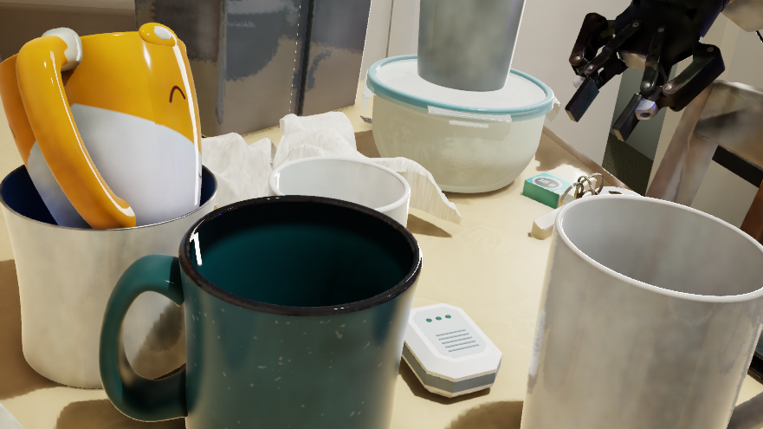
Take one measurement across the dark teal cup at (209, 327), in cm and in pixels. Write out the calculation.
Actual size ~ 12.2 cm
Endpoints: (105, 307), (399, 365)
Size in the image = sqrt((399 - 105)**2 + (365 - 307)**2) = 300 px
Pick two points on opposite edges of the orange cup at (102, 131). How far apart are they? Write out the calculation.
Actual size ~ 8.5 cm
Endpoints: (92, 34), (112, 228)
Size in the image = sqrt((112 - 92)**2 + (228 - 34)**2) = 195 px
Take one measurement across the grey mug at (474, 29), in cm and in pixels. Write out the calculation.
Actual size ~ 8.2 cm
Endpoints: (419, 23), (517, 35)
Size in the image = sqrt((517 - 419)**2 + (35 - 23)**2) = 99 px
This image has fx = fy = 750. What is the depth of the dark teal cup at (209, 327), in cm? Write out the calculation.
Depth = focal length * actual size / size in the image = 750 * 12.2 / 300 = 30.5 cm
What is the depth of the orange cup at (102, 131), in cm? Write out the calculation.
Depth = focal length * actual size / size in the image = 750 * 8.5 / 195 = 32.7 cm
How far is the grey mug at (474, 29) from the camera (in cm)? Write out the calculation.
Depth = focal length * actual size / size in the image = 750 * 8.2 / 99 = 62.1 cm
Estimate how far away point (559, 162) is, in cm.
73.2
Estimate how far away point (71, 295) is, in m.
0.336
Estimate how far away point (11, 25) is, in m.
1.321
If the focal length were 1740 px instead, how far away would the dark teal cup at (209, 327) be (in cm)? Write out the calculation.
Depth = focal length * actual size / size in the image = 1740 * 12.2 / 300 = 70.8 cm
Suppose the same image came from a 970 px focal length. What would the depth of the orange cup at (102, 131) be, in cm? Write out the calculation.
Depth = focal length * actual size / size in the image = 970 * 8.5 / 195 = 42.3 cm
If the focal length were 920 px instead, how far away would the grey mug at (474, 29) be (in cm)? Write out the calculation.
Depth = focal length * actual size / size in the image = 920 * 8.2 / 99 = 76.2 cm
